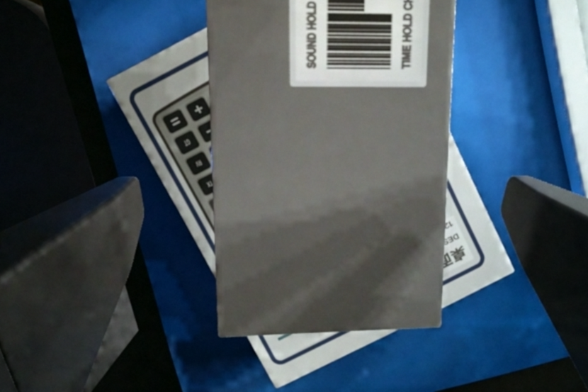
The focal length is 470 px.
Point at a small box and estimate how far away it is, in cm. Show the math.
Location: (326, 77)
Edges: (211, 160), (448, 160)
Apparent size = 448 − 211 = 237 px
True size ≈ 6.1 cm
Depth = focal length × true size ÷ apparent size = 470 × 6.1 ÷ 237 = 12.1 cm
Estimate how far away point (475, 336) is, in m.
0.284
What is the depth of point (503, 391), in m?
0.292
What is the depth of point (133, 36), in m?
0.256
